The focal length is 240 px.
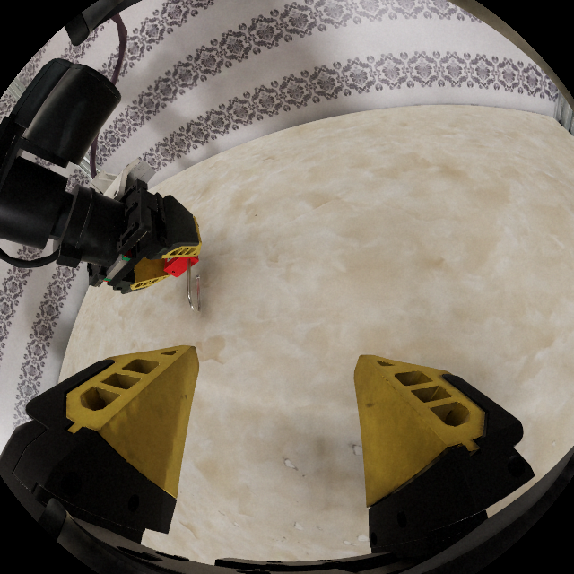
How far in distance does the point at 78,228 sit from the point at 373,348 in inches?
8.91

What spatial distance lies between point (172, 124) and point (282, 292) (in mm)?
494

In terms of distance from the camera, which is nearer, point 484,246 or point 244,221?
point 484,246

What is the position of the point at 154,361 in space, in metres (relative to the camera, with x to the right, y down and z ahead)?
(-0.045, 0.026, 0.069)

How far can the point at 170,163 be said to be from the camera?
20.11 inches

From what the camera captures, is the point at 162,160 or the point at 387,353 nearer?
the point at 387,353

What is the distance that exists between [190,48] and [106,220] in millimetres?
406

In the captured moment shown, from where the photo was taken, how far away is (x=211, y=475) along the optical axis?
0.151m

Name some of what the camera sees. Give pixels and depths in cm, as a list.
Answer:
- red padlock (178, 269): 24.2 cm

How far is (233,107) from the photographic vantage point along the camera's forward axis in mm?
370

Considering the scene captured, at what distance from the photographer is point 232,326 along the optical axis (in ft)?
0.714

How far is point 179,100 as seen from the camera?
351 mm

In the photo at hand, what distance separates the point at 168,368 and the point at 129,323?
307 millimetres

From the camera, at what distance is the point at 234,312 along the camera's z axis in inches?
8.84

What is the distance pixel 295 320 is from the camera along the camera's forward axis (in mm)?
194

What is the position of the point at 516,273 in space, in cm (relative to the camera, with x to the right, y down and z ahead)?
(18.7, -1.1, 12.8)

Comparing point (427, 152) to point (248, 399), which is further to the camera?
point (427, 152)

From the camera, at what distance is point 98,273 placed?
0.156m
